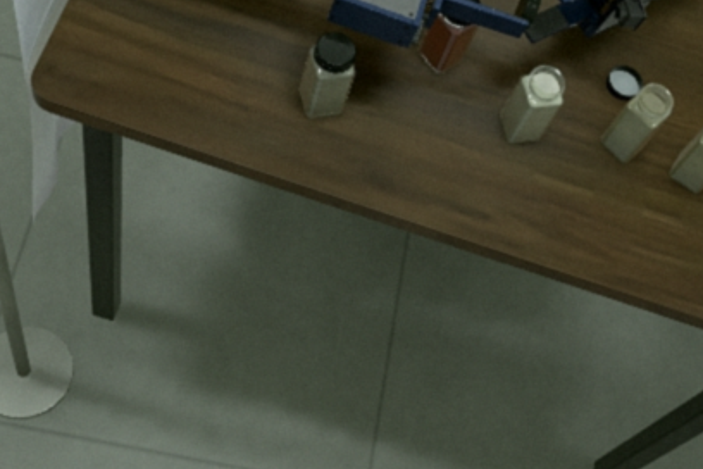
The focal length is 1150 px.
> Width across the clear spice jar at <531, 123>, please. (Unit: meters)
Approx. 0.050 meters.
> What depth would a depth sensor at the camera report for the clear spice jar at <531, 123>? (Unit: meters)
Approx. 1.197 meters.
